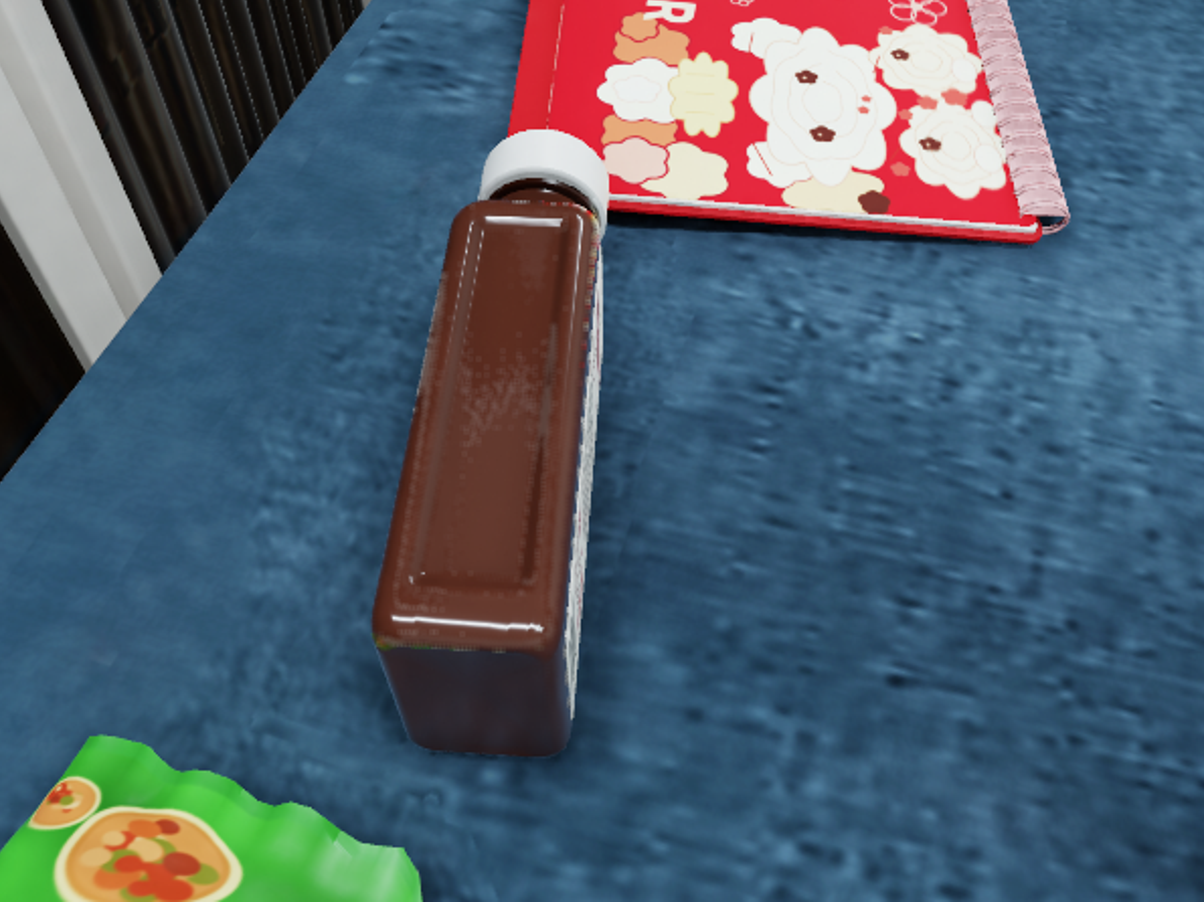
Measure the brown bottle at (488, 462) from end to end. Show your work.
Real span ≈ 14.6 cm
Edges: (465, 752), (511, 182)
Apparent span = √((511 − 465)² + (752 − 182)²) = 572 px
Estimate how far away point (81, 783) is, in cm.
24.5
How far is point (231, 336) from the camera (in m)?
0.346
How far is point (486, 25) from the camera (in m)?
0.444
